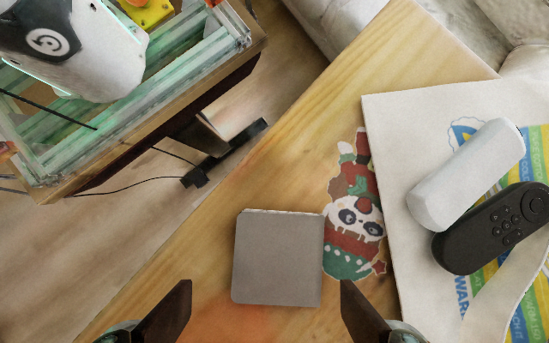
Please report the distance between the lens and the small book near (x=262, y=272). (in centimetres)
The camera is 13.5 cm from the small book near (x=262, y=272).
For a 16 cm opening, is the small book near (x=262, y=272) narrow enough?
Yes
